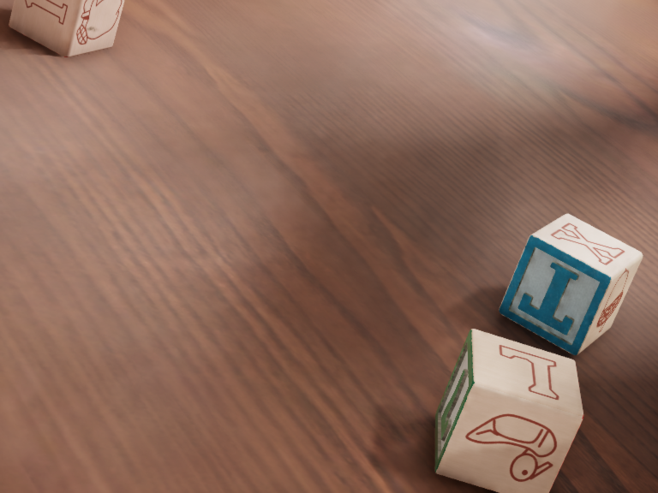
Tell me the distance from the camera to point (539, 90). Measure in inches. No need to be exact.
It's 28 inches away.
nearer the camera? point (592, 269) or point (535, 353)
Closer: point (535, 353)
Can you see whether point (126, 90) or the white block @ (510, 401) is farther from the camera?
Point (126, 90).
Tell me the distance between the white block @ (510, 401) and point (477, 225). Measure in inches. No need to be exact.
approx 7 inches
Compute the depth of point (278, 424) in camera coordinates. Measure in inches. No need to be exact.
The camera is 15 inches from point (278, 424).
